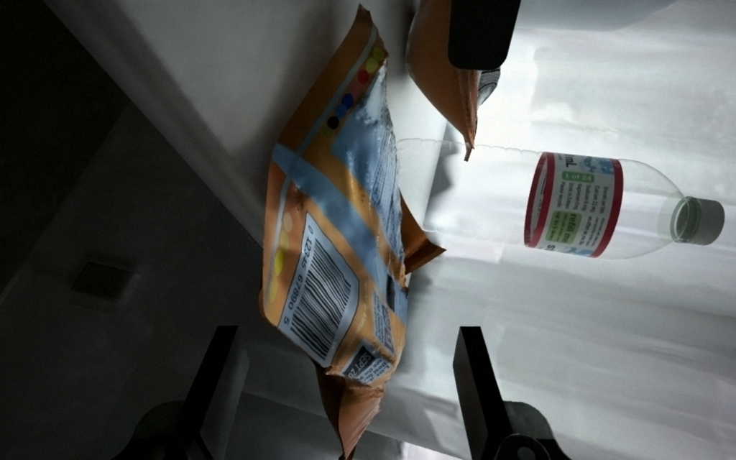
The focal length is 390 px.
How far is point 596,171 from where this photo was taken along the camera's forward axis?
8.73 inches

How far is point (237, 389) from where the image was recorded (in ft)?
0.425

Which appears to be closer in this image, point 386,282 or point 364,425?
point 386,282

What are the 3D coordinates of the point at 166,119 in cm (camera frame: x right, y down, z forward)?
(-4.6, -2.5, 8.9)

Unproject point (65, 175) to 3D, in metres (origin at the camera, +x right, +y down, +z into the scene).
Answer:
(-0.619, -0.111, 0.798)

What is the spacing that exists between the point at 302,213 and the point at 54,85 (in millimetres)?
917

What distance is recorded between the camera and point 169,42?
0.074 metres

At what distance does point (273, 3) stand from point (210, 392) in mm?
108

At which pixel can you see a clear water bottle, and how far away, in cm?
(500, 187), 22.9 cm

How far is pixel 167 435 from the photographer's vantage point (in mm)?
97

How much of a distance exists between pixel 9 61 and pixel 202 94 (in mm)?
869

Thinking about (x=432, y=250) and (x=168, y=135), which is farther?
(x=432, y=250)

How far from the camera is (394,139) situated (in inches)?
6.59

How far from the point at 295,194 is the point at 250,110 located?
0.025 meters

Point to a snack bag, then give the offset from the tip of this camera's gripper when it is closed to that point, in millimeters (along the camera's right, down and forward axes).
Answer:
(331, 164), offset (-4, -55, -27)

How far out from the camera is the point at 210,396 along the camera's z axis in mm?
109

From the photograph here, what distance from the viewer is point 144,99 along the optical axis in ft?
0.275

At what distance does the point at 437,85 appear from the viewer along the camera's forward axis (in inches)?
9.46

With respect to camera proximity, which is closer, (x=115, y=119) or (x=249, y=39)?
(x=249, y=39)
